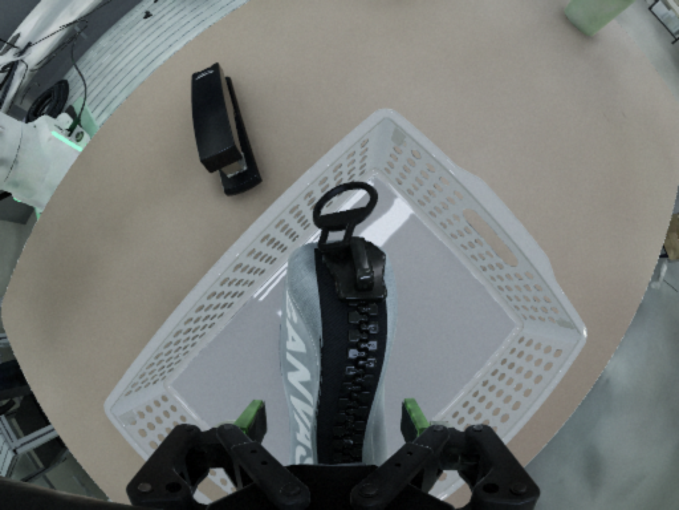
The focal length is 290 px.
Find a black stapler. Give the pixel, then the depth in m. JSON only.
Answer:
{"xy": [224, 153], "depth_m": 0.179}

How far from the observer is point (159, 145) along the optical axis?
0.774 feet

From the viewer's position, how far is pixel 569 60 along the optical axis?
9.72 inches

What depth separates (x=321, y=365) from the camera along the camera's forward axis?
132mm

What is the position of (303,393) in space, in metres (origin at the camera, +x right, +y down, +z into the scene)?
(-0.024, 0.093, 0.180)

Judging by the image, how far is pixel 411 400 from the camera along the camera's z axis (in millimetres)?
153

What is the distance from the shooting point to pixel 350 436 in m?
0.126

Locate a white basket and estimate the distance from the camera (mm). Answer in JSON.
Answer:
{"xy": [448, 292], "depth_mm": 224}

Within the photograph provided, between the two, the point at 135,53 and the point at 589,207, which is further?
the point at 135,53

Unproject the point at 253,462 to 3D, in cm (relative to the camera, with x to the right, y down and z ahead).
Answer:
(-3.1, 7.5, 8.4)

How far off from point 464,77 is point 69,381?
0.556 metres

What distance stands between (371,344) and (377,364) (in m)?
0.010

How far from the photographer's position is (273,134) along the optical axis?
23.6 cm

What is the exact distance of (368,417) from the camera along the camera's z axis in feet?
0.417

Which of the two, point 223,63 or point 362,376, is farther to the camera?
point 223,63

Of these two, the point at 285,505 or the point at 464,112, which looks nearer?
the point at 285,505

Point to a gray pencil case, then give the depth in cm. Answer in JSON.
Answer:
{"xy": [321, 287], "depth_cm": 14.4}

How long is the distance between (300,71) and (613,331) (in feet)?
1.437

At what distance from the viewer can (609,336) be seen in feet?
0.726

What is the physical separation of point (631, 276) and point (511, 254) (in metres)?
0.203
